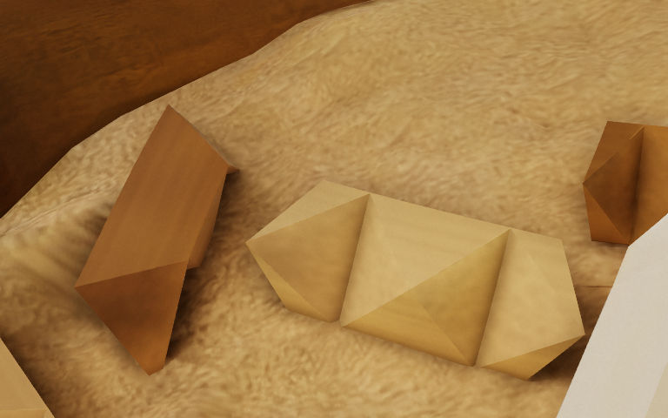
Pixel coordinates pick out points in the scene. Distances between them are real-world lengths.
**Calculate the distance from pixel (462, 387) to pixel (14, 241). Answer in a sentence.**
The segment joining pixel (462, 387) and pixel (14, 241) has a length of 11 centimeters.

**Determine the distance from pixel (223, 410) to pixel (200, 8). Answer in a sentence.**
Between pixel (223, 410) and pixel (200, 8), the distance is 14 centimeters.

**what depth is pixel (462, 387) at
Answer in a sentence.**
From the viewpoint of this photo, pixel (462, 387) is 26 centimeters away.

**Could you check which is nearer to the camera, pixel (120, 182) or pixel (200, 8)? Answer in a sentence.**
For pixel (120, 182) versus pixel (200, 8), closer to the camera is pixel (120, 182).

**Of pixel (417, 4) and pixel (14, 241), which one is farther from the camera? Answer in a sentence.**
Of the pair pixel (14, 241) and pixel (417, 4), the one farther out is pixel (417, 4).

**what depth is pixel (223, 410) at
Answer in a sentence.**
Measured from the camera, pixel (223, 410) is 25 centimeters away.

